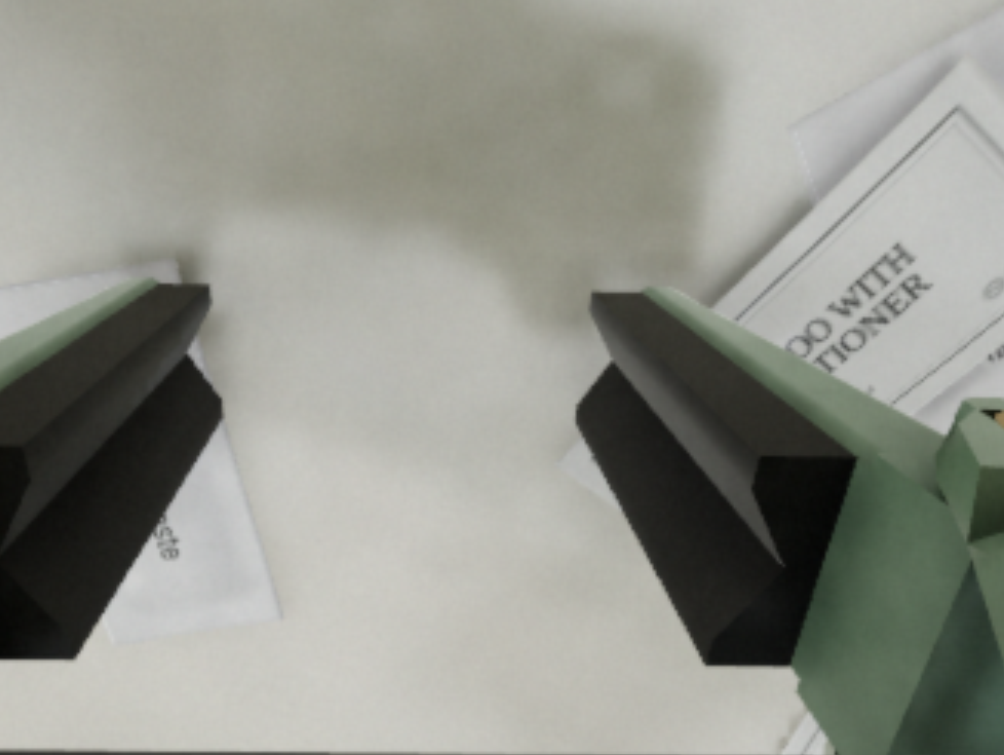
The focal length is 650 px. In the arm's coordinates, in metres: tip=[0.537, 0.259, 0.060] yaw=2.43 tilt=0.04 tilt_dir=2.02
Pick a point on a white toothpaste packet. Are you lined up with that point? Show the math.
White toothpaste packet: at (814, 140)
Spot straight below the gripper: (398, 312)
Gap right in the picture ~ 0.070 m
Gap up in the picture ~ 0.031 m
Picture right, in the arm's axes = (cos(yaw), sin(yaw)) = (cos(2.43), sin(2.43)) = (-0.757, 0.653)
Picture up, in the arm's axes = (-sin(yaw), cos(yaw)) = (-0.653, -0.757)
Move = gap right * picture right + gap up * picture up = 0.070 * (-0.757, 0.653) + 0.031 * (-0.653, -0.757) = (-0.073, 0.022) m
Target = tip + move = (0.537, 0.259) + (-0.073, 0.022) = (0.464, 0.281) m
Distance to move = sqrt((-0.073)**2 + 0.022**2) = 0.076 m
Lined up (within 0.02 m)? 0.076 >= 0.02, so no
